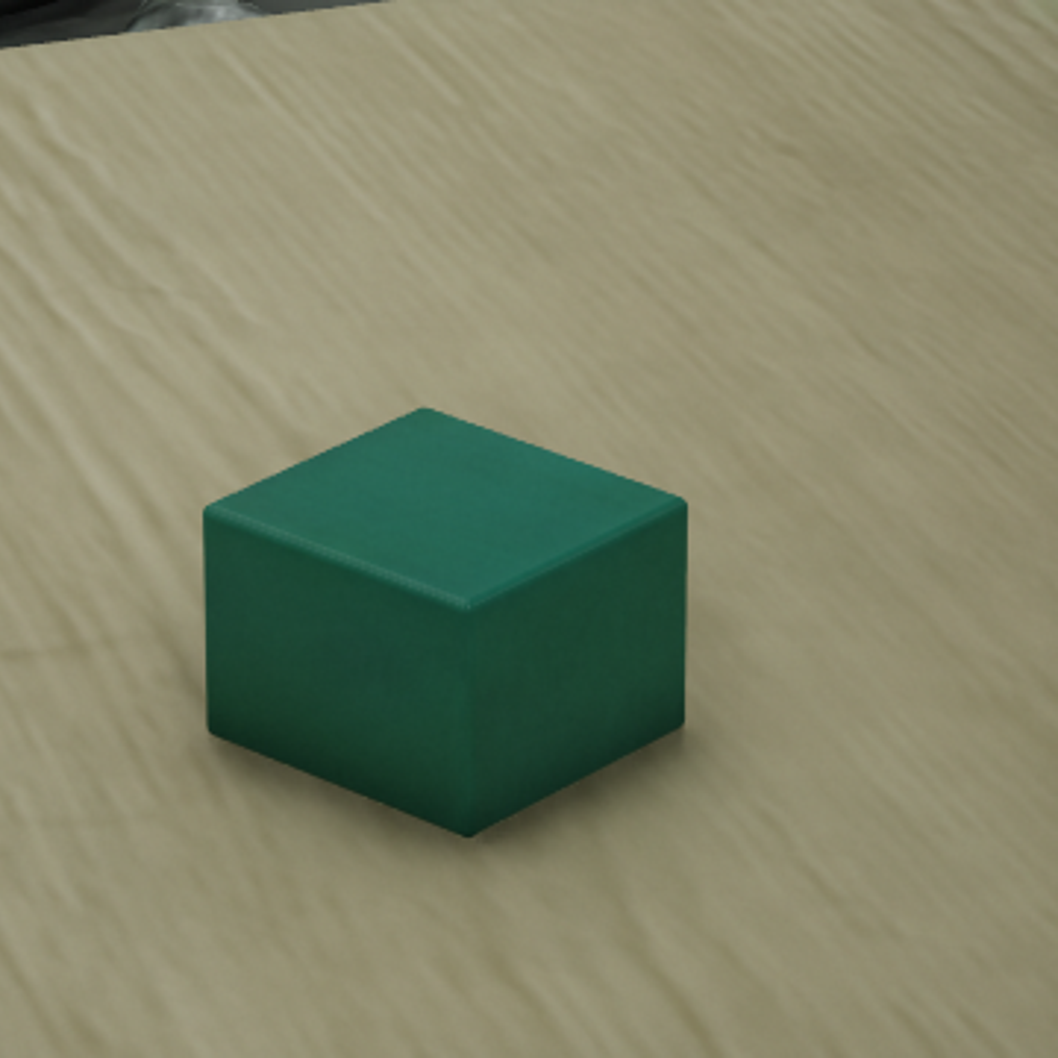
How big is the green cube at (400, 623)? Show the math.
Actual span: about 4.6 cm
Opposite edges: (205, 623), (686, 623)
Apparent span = 686 - 205 = 481 px
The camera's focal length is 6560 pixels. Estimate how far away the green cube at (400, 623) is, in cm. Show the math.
Depth = focal length * actual span / apparent span = 6560 * 4.6 / 481 = 62.7 cm
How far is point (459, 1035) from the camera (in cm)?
57.9
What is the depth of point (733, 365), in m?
0.713
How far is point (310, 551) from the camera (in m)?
0.615
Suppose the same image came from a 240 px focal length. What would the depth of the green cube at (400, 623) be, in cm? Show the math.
Depth = focal length * actual span / apparent span = 240 * 4.6 / 481 = 2.3 cm
